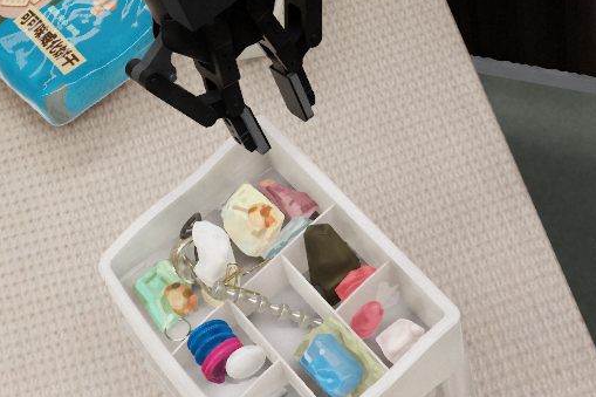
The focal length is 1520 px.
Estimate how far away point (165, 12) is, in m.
0.852
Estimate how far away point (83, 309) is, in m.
1.258
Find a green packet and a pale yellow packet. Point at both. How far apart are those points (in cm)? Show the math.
Green packet: at (152, 289), depth ~ 102.8 cm
Pale yellow packet: at (255, 228), depth ~ 102.0 cm
Offset in the image plane ~ 8.1 cm
Depth offset = 102.8 - 102.0 = 0.8 cm
Total distance = sqrt(offset in the image plane**2 + depth offset**2) = sqrt(8.1**2 + 0.8**2) = 8.1 cm
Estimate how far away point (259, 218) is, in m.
1.019
